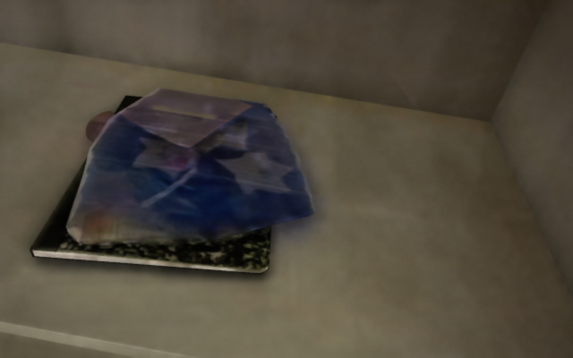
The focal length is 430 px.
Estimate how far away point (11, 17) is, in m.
0.586
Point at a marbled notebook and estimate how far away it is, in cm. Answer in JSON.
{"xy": [181, 255], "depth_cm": 34.3}
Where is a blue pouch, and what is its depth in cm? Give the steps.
Location: (170, 172)
Edges: (85, 168), (299, 160)
Size in the image = √((299 − 85)² + (168 − 160)²) = 214 px
Actual size ≈ 20.7 cm
Depth = focal length × actual size / size in the image = 430 × 20.7 / 214 = 41.6 cm
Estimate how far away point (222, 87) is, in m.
0.583
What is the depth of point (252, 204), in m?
0.382
